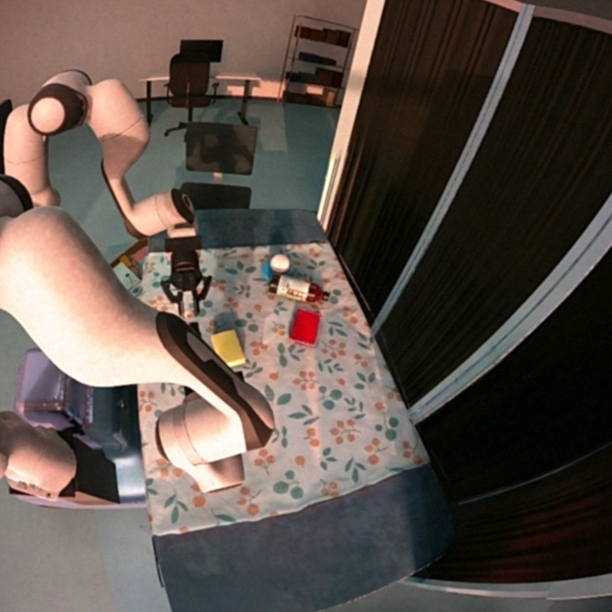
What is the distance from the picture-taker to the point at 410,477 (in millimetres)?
699

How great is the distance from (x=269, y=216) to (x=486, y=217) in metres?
0.877

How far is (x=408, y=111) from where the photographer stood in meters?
0.820

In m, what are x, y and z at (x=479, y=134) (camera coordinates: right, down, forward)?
(0.476, -0.469, 0.681)

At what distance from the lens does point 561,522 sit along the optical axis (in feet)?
1.169

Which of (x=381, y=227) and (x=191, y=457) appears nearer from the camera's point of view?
(x=191, y=457)

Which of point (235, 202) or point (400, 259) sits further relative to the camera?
point (235, 202)

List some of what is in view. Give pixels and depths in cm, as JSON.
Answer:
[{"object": "dark red bottle", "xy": [286, 282], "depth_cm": 97.2}, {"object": "yellow sponge", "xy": [222, 347], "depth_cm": 81.2}]

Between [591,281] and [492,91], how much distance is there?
560mm

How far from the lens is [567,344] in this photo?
1.529ft

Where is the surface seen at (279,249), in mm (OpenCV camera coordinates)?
(-100, -210, 1159)

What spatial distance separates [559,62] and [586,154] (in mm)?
239

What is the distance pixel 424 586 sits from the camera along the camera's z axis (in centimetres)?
54.2

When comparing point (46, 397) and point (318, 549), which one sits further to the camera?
point (46, 397)

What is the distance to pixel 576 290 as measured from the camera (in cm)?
41.7

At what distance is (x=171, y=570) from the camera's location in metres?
0.456

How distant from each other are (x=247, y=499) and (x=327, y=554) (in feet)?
0.736

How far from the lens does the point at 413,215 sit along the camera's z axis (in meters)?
1.012
